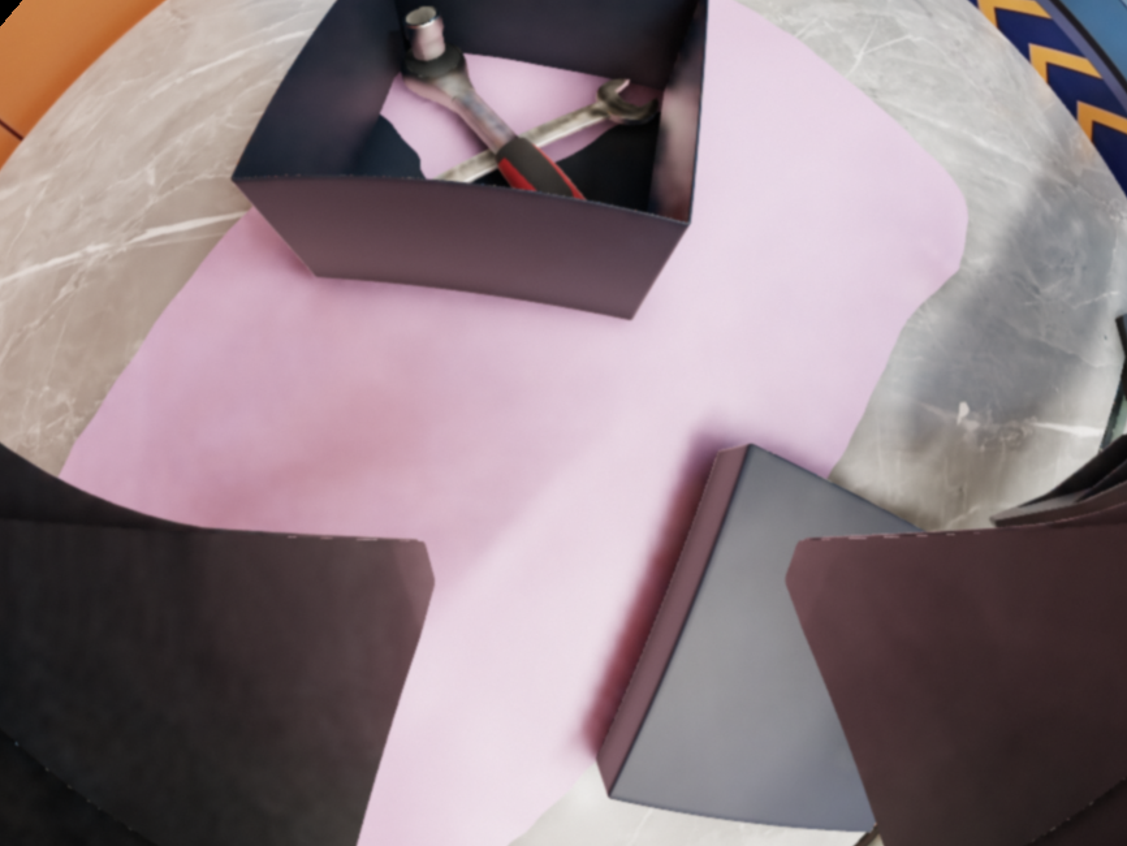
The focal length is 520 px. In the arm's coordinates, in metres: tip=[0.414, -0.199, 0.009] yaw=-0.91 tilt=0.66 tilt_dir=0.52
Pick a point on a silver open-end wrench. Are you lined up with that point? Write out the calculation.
Silver open-end wrench: at (605, 95)
Spot straight below the gripper: (574, 535)
Error right in the image ~ 0.011 m
Error up in the image ~ 0.187 m
Image right, in the arm's axes = (cos(yaw), sin(yaw)) = (cos(-0.91), sin(-0.91)) = (0.614, -0.790)
Image up, in the arm's axes = (-sin(yaw), cos(yaw)) = (0.790, 0.614)
Move = error right * image right + error up * image up = 0.011 * (0.614, -0.790) + 0.187 * (0.790, 0.614) = (0.154, 0.106) m
Goal = tip + move = (0.414, -0.199) + (0.154, 0.106) = (0.568, -0.093) m
Length of the move = sqrt(0.154**2 + 0.106**2) = 0.187 m
Lined up (within 0.02 m)? 0.187 >= 0.02, so no
